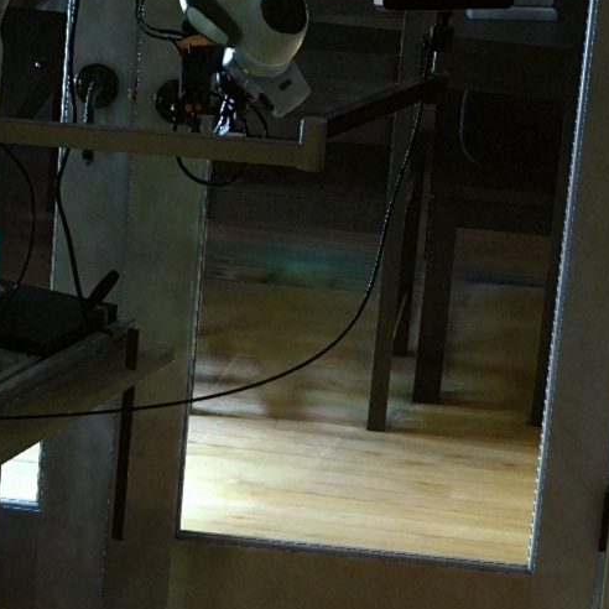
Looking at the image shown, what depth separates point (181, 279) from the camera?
204.81 inches

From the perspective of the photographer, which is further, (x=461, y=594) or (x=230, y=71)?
(x=461, y=594)

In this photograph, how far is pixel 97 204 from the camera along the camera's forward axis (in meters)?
5.232

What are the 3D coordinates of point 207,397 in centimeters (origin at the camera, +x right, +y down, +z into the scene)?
(-11.9, 11.4, 430.1)

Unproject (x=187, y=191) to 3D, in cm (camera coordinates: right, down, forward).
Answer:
(-17.2, -16.6, 516.1)

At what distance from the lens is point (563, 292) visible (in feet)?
16.993

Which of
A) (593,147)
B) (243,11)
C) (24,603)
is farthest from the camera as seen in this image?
(24,603)

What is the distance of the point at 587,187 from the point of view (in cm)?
512.7

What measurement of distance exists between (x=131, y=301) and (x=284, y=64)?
53.5 centimetres

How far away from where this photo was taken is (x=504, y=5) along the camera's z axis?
14.228 feet

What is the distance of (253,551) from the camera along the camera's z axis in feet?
17.478

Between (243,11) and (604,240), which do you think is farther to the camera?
(604,240)

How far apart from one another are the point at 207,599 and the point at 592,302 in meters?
0.751

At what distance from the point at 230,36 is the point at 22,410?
0.690m

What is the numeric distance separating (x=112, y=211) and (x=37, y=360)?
79.7 cm

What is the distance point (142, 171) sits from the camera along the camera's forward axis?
5.155 meters

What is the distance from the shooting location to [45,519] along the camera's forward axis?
5391 mm

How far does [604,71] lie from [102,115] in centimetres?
74.4

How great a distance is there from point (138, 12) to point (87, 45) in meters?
0.091

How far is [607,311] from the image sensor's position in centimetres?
518.2

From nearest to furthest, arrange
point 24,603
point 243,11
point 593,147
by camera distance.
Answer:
point 243,11 < point 593,147 < point 24,603

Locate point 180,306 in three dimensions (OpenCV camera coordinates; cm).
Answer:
(-18.5, 0.3, 521.5)
